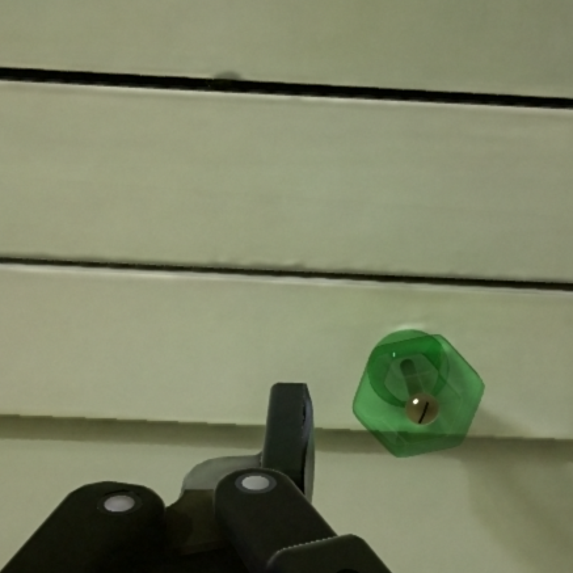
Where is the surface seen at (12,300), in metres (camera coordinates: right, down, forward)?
(-0.071, 0.004, 0.220)

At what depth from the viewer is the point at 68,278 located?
218mm

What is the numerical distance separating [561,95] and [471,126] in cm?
2.3

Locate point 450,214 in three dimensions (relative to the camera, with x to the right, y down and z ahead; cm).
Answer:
(4.3, -1.9, 21.5)

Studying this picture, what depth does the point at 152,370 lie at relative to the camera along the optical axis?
8.84 inches

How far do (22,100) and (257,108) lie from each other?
0.189ft

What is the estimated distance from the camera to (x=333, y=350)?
0.728ft

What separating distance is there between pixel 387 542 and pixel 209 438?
6.2 cm

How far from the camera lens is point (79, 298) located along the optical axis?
0.719 ft

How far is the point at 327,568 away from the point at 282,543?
0.49 inches

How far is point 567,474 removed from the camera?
9.39 inches

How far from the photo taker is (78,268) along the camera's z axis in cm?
21.9

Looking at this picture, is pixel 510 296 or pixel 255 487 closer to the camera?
pixel 255 487

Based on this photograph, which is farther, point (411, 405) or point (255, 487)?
point (411, 405)

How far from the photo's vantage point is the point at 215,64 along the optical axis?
0.669 feet

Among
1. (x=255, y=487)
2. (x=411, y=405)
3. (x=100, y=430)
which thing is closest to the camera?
(x=255, y=487)

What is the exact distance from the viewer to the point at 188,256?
218 millimetres

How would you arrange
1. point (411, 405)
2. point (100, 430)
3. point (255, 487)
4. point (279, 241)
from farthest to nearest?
point (100, 430)
point (279, 241)
point (411, 405)
point (255, 487)

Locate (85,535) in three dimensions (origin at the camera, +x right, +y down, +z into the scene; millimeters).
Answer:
(-25, 31, 105)

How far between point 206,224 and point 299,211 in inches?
0.96

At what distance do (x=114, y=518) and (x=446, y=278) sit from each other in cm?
13.9

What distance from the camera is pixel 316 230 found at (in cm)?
21.6
